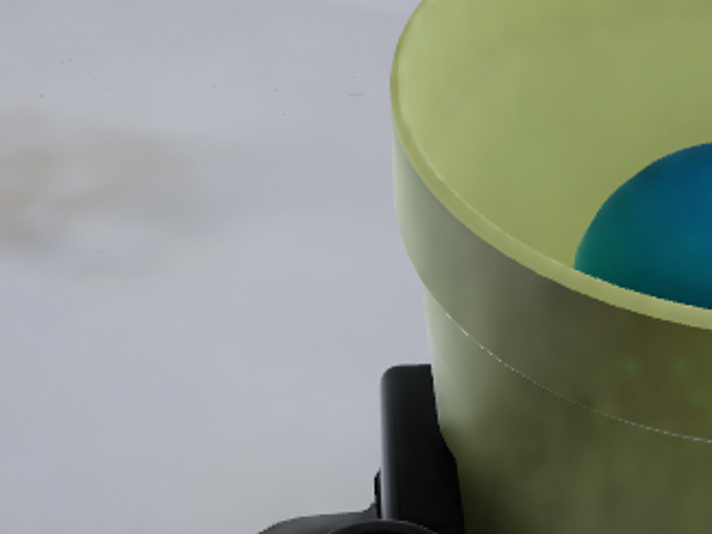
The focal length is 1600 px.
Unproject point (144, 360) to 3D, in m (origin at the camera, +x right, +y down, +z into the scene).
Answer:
(-0.030, 0.013, 0.227)

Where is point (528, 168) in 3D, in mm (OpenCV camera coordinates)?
(17, -10, 155)

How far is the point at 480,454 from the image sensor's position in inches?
5.24

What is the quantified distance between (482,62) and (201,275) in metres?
0.10

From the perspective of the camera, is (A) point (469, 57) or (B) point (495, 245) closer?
(B) point (495, 245)

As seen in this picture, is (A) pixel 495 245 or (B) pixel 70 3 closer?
(A) pixel 495 245

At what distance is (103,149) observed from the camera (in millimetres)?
266

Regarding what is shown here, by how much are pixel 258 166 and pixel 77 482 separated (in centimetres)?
7.0

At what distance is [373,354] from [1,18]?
0.11 meters

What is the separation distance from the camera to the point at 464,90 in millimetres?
144

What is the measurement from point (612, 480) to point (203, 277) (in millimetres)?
127

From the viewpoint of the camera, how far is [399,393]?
15.4 centimetres

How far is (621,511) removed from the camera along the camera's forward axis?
0.404 ft

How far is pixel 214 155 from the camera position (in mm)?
263

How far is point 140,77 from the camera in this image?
0.923ft

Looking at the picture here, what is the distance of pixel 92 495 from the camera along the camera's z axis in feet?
0.68

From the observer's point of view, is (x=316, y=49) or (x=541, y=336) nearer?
(x=541, y=336)

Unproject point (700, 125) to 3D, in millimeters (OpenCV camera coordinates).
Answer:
(34, -14, 160)

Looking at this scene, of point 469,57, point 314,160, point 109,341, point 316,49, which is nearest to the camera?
point 469,57

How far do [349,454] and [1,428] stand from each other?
0.156 ft

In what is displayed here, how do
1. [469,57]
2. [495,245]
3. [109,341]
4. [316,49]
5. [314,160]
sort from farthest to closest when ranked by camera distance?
[316,49] > [314,160] > [109,341] > [469,57] > [495,245]

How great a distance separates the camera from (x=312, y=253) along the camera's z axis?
0.24 metres
